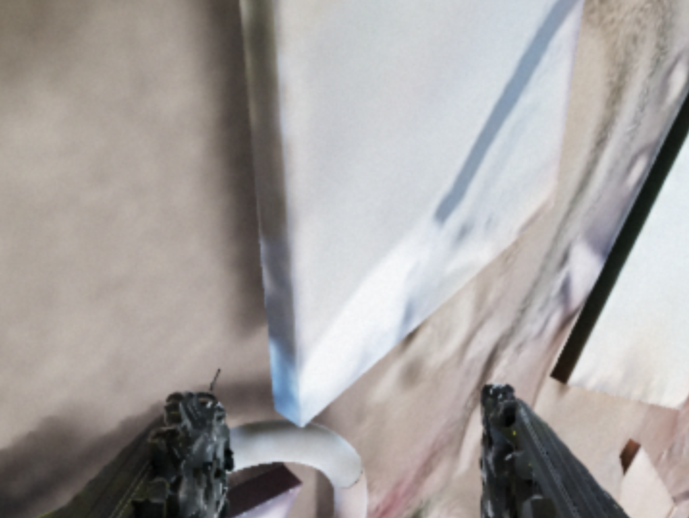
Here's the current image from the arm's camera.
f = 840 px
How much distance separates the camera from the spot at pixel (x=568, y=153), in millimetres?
The spot at pixel (x=568, y=153) sits about 267 mm away.
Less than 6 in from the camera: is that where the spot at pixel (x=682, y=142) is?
No
